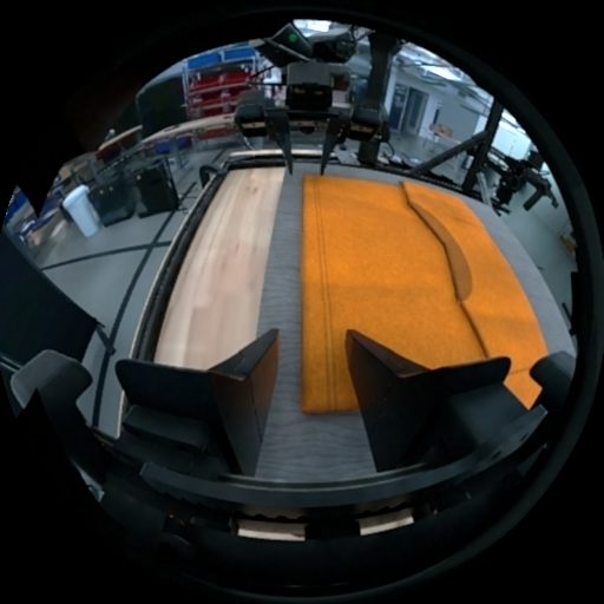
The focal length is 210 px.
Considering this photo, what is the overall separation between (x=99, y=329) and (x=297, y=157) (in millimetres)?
1589

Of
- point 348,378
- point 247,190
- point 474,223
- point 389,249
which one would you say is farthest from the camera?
point 247,190

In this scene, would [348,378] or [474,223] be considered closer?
[348,378]

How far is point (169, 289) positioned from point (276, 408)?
0.21 m

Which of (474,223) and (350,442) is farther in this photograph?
(474,223)

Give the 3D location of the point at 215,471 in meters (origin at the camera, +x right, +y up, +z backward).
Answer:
(-0.019, -0.037, -0.033)

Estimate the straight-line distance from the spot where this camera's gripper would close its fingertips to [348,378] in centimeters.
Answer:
3.0

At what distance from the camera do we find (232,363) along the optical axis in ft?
0.21

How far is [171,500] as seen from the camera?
0.03 metres

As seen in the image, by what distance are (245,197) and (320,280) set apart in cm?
30.9

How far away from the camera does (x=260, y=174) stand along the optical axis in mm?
436

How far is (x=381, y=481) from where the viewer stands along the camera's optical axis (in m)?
0.03

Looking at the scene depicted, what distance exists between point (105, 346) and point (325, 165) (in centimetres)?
154.6

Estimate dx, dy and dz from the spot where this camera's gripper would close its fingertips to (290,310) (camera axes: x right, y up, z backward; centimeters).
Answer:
(-1.3, 1.4, -2.9)

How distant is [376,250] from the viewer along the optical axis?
17.3cm

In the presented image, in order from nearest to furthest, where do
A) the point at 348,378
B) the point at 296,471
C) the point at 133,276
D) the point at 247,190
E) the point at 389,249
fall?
1. the point at 296,471
2. the point at 348,378
3. the point at 389,249
4. the point at 247,190
5. the point at 133,276

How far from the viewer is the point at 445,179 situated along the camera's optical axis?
49.5 cm

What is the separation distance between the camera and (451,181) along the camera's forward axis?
1.576ft

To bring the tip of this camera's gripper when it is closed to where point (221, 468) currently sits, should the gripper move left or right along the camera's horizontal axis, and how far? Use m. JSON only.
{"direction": "left", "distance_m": 0.025}

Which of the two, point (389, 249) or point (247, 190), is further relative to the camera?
point (247, 190)

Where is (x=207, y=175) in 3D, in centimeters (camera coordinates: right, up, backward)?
(-21.9, 29.3, -39.8)

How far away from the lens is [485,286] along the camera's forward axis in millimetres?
154

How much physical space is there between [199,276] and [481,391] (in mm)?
284

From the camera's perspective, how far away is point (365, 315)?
0.14m

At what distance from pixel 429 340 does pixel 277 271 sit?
12.1 cm

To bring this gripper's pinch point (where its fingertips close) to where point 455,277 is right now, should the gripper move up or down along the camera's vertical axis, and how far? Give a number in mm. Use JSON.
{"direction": "up", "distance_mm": 42}

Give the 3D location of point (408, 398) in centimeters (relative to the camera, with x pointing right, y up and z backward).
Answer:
(2.9, -2.6, -4.9)
